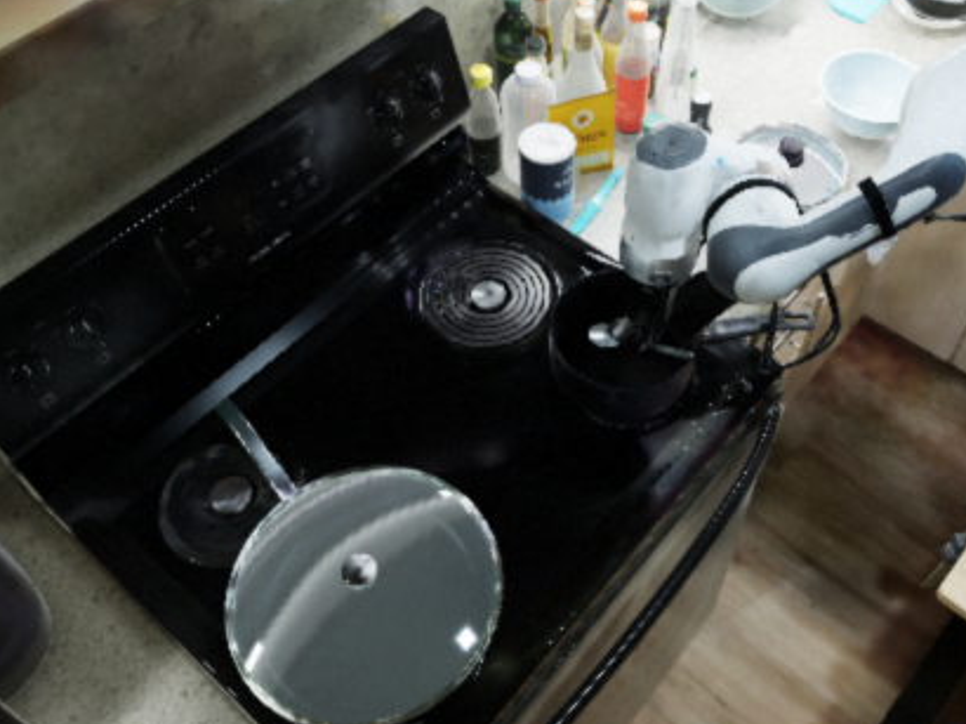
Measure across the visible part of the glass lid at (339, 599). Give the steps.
True span: about 29.6 cm
Opposite edges: (226, 599), (501, 599)
Span in the image = 501 - 226 = 275 px
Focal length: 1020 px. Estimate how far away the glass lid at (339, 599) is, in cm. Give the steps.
Distance = focal length * true span / span in the image = 1020 * 29.6 / 275 = 109.8 cm
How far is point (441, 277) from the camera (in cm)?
147.3
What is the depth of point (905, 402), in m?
2.42
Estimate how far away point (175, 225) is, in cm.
119.5
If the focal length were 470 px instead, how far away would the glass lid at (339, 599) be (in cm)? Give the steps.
Distance = focal length * true span / span in the image = 470 * 29.6 / 275 = 50.6 cm
